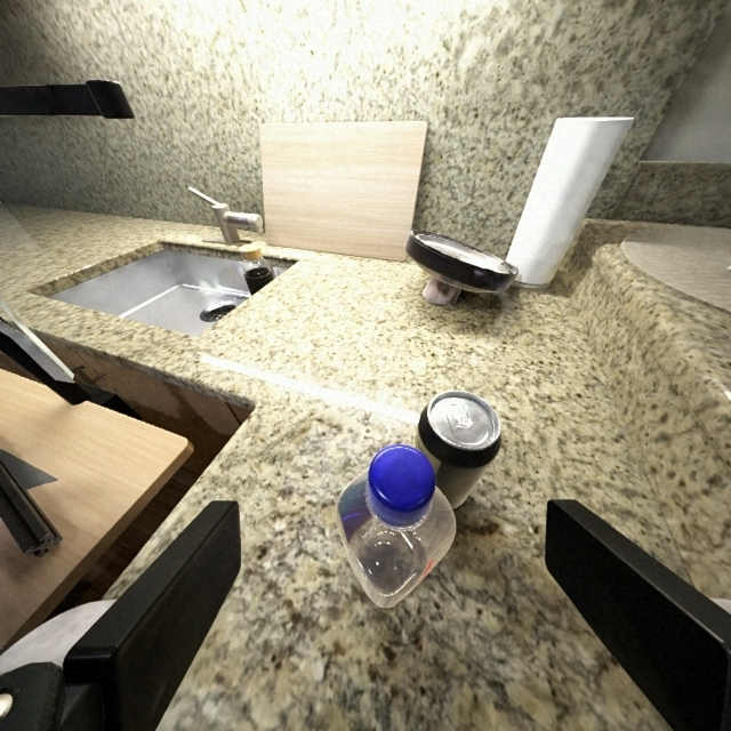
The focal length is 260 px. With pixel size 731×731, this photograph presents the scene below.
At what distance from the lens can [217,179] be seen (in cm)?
85.6

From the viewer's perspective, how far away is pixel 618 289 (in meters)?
0.40

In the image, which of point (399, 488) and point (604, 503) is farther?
point (604, 503)

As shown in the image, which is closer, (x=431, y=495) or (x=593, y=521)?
(x=593, y=521)

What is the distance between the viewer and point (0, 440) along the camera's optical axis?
1.265 feet

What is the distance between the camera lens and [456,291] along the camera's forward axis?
542 mm

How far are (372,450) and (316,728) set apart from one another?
0.666ft

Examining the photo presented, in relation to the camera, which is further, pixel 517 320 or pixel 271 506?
pixel 517 320

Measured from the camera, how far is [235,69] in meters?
0.65

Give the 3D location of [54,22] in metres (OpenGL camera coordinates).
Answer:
(-0.869, 0.958, -0.718)

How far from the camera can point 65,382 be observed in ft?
1.34

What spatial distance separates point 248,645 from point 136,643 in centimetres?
24.5

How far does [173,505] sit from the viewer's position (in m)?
1.13

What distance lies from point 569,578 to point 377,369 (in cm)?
35.5

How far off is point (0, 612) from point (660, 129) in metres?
1.18

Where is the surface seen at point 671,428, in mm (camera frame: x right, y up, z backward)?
(323, -67, -272)

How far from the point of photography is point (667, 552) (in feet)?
0.78
